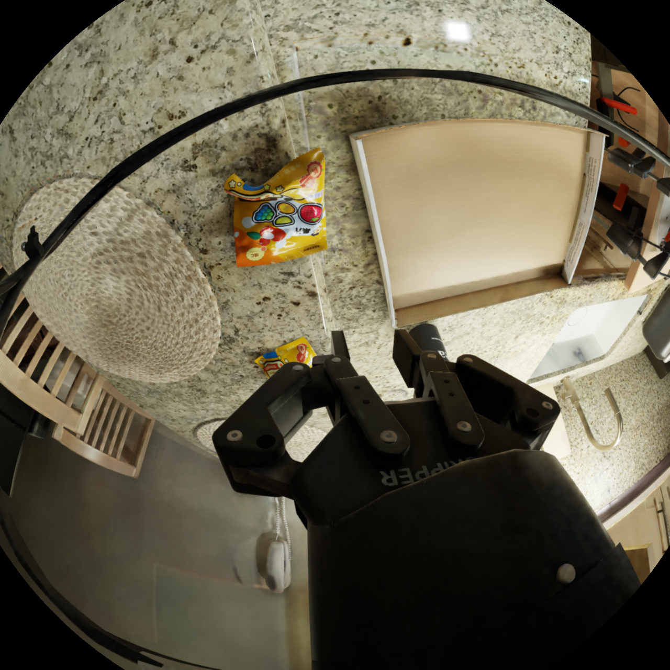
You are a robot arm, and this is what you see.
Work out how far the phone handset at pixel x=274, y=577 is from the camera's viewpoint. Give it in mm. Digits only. 602
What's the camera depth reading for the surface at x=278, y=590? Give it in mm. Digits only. 575
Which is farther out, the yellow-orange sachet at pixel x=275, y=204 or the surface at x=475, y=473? yellow-orange sachet at pixel x=275, y=204
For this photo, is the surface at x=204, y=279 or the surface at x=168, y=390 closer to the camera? surface at x=204, y=279
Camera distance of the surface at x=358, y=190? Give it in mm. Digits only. 326
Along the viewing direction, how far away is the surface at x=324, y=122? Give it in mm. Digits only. 253
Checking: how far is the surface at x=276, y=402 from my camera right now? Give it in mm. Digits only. 101
